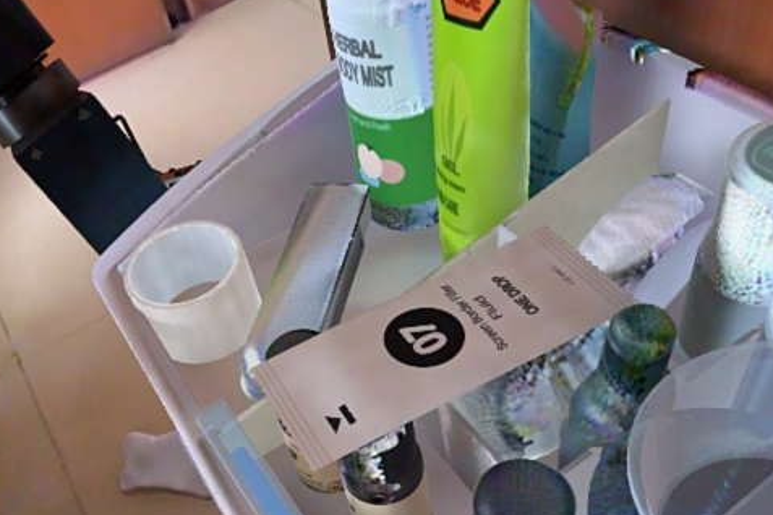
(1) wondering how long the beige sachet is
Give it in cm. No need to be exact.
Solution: 10 cm
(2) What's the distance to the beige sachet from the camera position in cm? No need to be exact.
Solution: 21 cm
